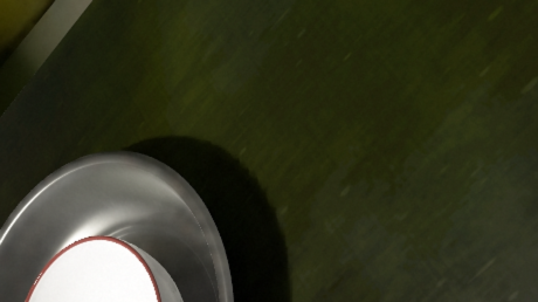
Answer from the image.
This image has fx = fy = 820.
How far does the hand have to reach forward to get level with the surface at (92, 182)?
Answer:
About 19.0 cm, forward only.
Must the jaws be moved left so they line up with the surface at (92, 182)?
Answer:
yep
